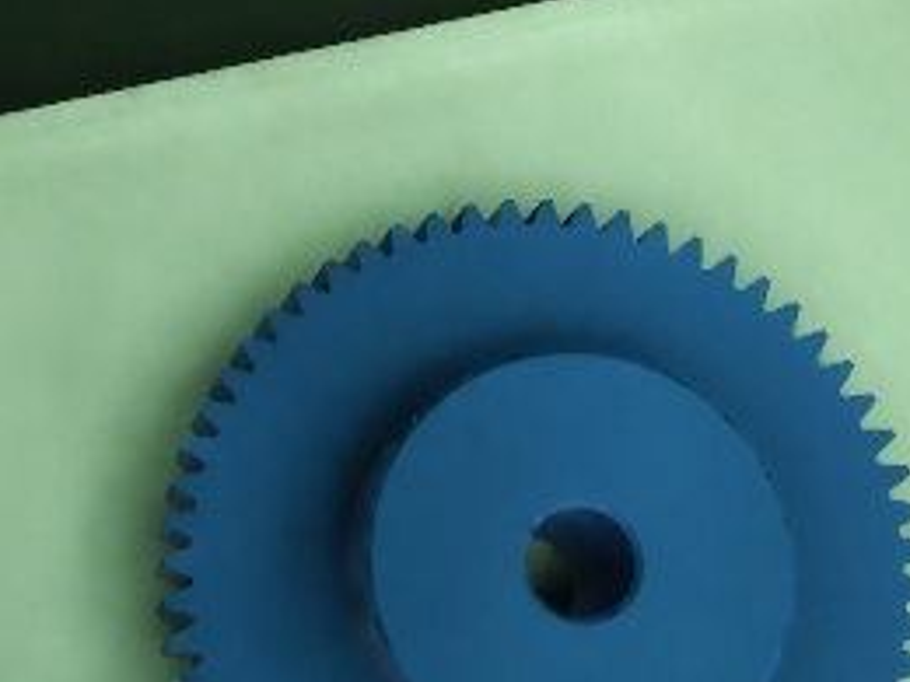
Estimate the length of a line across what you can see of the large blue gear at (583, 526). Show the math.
True span ≈ 6.0 cm
Edges: (161, 526), (903, 526)
Span in the image = 903 - 161 = 742 px
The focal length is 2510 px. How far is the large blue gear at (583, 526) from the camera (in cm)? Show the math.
Distance from the camera = focal length × true span / span in the image = 2510 × 6.0 / 742 = 20.3 cm
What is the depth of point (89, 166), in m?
0.217
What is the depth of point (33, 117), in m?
0.218
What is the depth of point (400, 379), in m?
0.204
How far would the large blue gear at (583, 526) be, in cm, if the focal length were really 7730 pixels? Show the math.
Distance from the camera = focal length × true span / span in the image = 7730 × 6.0 / 742 = 62.5 cm
